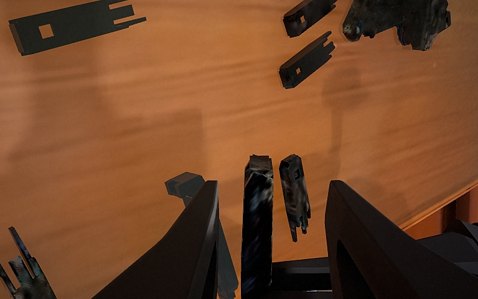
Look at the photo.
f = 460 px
### Set the gripper width for the small black clip near (290, 80): how wide is it?
approx. 1.5 centimeters

